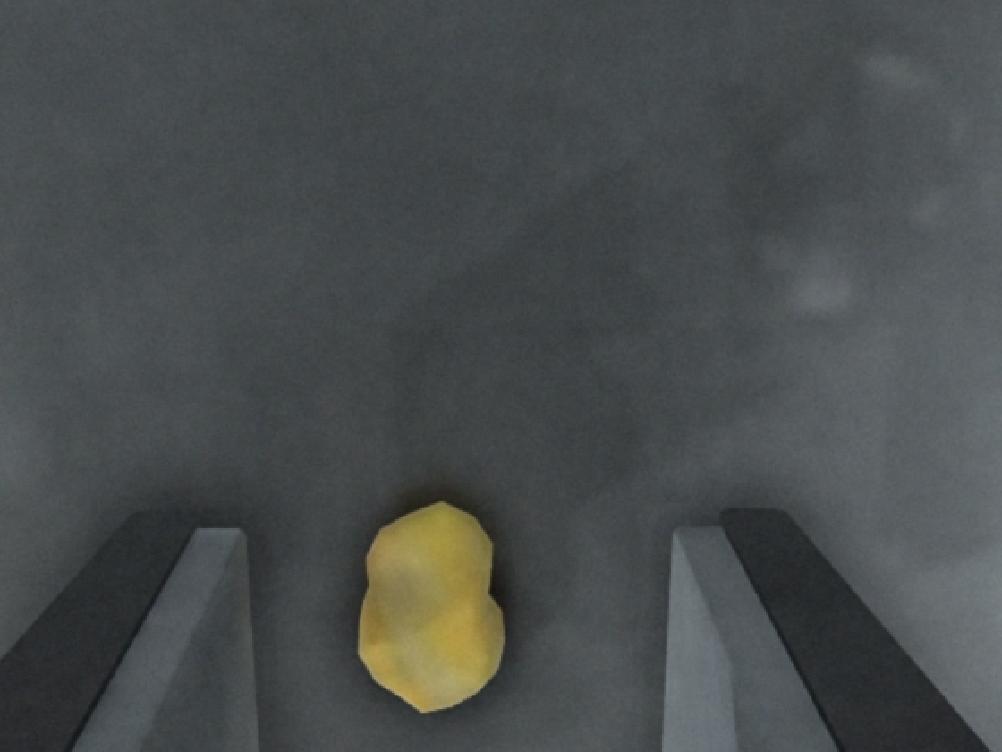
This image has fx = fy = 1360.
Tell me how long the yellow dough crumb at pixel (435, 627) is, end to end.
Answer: 1.5cm
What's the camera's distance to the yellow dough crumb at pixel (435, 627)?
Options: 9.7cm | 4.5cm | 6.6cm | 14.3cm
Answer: 9.7cm
